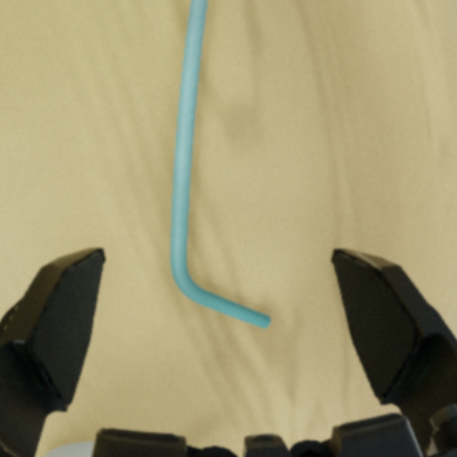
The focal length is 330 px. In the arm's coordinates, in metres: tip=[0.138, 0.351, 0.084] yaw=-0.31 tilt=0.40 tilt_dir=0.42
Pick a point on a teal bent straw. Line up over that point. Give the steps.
Teal bent straw: pixel (188, 102)
Where the gripper would land: (190, 228)
Gap right in the picture ≈ -0.004 m
Gap up in the picture ≈ 0.054 m
Picture right, in the arm's axes = (cos(yaw), sin(yaw)) = (cos(-0.31), sin(-0.31)) = (0.952, -0.305)
Picture up, in the arm's axes = (-sin(yaw), cos(yaw)) = (0.305, 0.952)
Move = gap right · picture right + gap up · picture up = -0.004 · (0.952, -0.305) + 0.054 · (0.305, 0.952) = (0.013, 0.053) m
Goal = tip + move = (0.138, 0.351) + (0.013, 0.053) = (0.151, 0.404) m
Distance to move = √(0.013² + 0.053²) = 0.055 m
Lined up already (within 0.02 m)? 0.055 ≥ 0.02, so no
